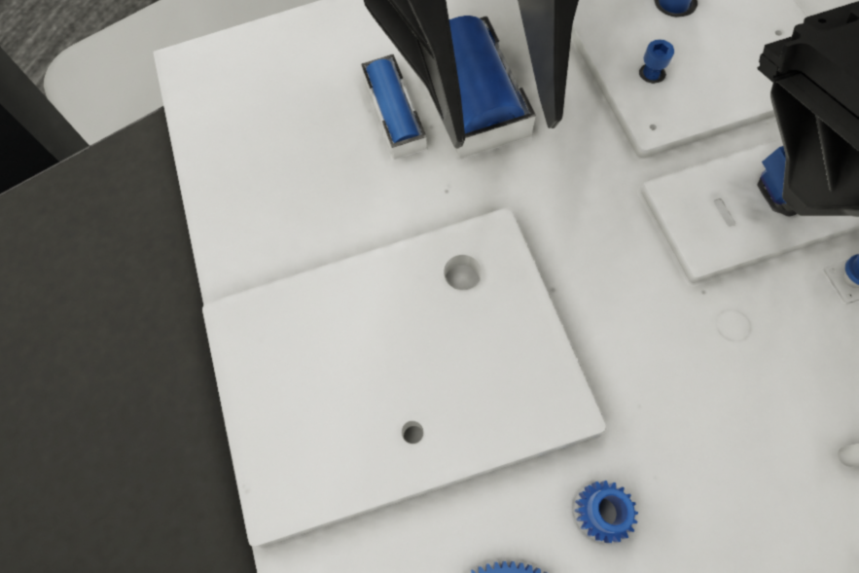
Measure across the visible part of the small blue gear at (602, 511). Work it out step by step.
True size ≈ 2.5 cm
Endpoints: (574, 511), (636, 511)
Size in pixels = 636 - 574 = 62 px
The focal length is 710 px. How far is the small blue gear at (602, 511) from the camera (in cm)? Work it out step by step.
Depth = focal length · true size / size in pixels = 710 · 2.5 / 62 = 28.6 cm
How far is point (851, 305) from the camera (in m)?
0.310
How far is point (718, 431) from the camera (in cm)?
29.4
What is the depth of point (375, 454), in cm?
29.2
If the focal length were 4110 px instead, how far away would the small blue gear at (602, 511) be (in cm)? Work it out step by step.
Depth = focal length · true size / size in pixels = 4110 · 2.5 / 62 = 165.7 cm
